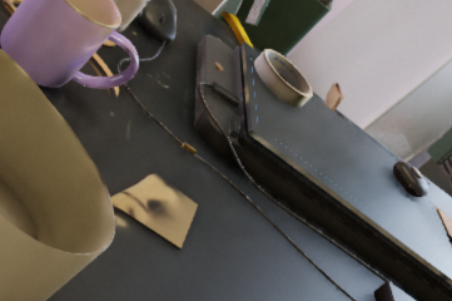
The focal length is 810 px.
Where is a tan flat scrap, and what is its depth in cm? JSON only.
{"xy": [149, 212], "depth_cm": 73.6}
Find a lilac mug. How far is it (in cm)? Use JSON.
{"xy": [41, 19], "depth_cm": 73.7}
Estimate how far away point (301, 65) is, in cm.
305.3
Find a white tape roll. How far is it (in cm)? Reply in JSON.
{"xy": [279, 88], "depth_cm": 104.6}
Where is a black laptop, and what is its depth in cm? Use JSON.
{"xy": [367, 206], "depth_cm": 98.6}
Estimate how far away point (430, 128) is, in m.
2.439
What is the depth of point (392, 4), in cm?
279.8
